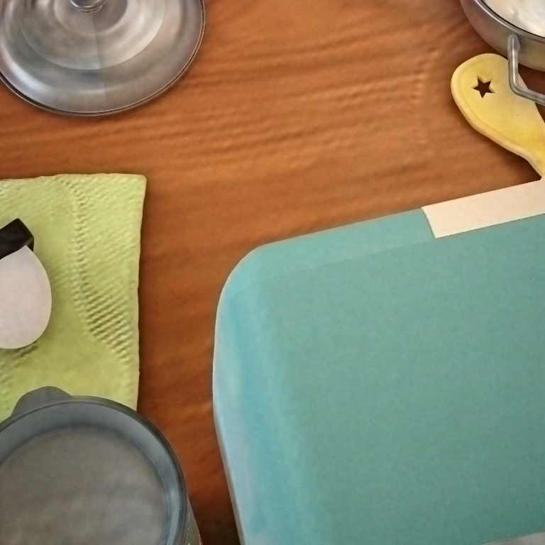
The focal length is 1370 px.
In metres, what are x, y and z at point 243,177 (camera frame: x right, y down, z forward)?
(-0.012, -0.038, 0.538)

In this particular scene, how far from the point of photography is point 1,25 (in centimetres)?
56.2

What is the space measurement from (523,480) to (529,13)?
0.29 m

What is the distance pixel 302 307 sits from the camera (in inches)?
13.58

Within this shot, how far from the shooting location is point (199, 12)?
56.9cm

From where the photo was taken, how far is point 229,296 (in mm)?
355

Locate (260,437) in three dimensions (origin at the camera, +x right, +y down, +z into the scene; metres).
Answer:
(-0.003, 0.041, 0.340)

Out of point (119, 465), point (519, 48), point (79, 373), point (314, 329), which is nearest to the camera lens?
point (314, 329)

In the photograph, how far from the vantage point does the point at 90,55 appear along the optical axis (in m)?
0.55

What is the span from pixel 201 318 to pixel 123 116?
0.314 feet

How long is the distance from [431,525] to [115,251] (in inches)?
9.00

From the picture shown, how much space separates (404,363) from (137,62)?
0.830 ft

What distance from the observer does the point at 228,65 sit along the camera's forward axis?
561 millimetres

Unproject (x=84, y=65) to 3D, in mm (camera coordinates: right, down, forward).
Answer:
(-76, -83, 549)

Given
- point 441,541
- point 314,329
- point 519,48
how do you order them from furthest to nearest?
1. point 519,48
2. point 314,329
3. point 441,541

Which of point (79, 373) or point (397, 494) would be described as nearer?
point (397, 494)

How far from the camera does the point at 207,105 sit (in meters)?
0.55

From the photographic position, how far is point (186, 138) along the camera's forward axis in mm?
546

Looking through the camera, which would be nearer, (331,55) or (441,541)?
(441,541)

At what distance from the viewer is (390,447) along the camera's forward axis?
329 mm

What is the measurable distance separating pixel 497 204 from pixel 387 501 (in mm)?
86

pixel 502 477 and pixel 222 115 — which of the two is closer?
pixel 502 477

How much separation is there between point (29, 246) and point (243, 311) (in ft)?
0.57
